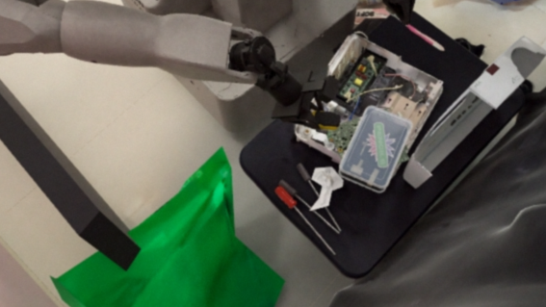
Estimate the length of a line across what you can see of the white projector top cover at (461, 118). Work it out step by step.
Physical size ≈ 37.5 cm
Opposite edges: (403, 177), (536, 44)
Size in pixels = √((536 − 403)² + (177 − 44)²) = 188 px
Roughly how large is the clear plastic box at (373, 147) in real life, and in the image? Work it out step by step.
Physical size ≈ 17.3 cm
Opposite edges: (358, 185), (389, 112)
Size in pixels = √((389 − 358)² + (185 − 112)²) = 79 px
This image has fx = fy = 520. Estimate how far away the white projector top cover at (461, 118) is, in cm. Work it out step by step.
Depth = focal length × physical size / size in pixels = 520 × 37.5 / 188 = 103.7 cm
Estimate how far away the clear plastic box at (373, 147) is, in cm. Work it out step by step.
Depth = focal length × physical size / size in pixels = 520 × 17.3 / 79 = 113.9 cm
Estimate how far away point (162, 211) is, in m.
1.237
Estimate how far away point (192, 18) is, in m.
0.878
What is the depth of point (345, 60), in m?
1.257
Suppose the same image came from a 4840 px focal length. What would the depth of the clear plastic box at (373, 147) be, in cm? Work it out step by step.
Depth = focal length × physical size / size in pixels = 4840 × 17.3 / 79 = 1059.9 cm
